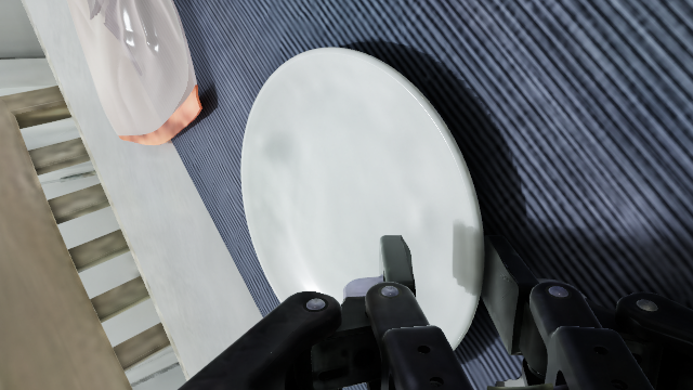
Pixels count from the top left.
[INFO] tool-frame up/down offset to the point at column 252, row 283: 6.9 cm down
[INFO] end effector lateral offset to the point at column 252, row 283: 8.9 cm to the left
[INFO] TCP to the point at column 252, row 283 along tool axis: 11.0 cm
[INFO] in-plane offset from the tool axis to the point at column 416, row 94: 0.9 cm to the left, then 5.4 cm up
